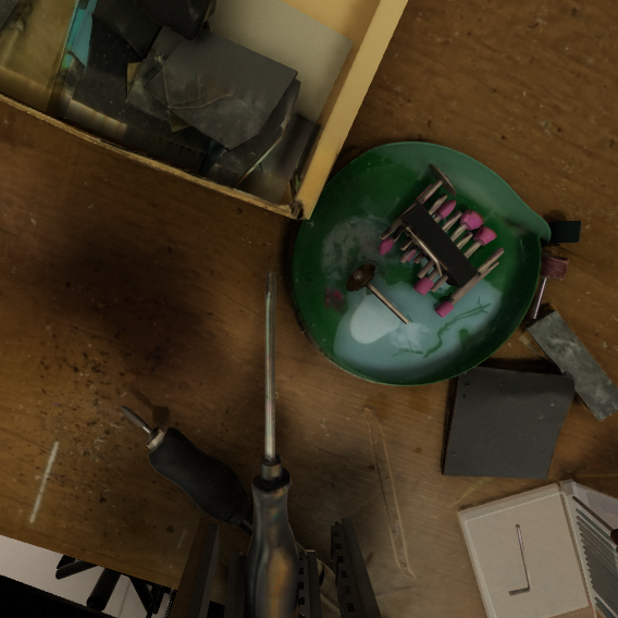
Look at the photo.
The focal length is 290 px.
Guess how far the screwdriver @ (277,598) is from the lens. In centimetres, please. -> 10.7 centimetres
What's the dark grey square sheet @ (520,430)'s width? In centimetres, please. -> 6.3 centimetres
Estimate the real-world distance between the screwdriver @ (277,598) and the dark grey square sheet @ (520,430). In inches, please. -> 6.1 inches
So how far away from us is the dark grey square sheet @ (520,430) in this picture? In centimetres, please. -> 16.9 centimetres
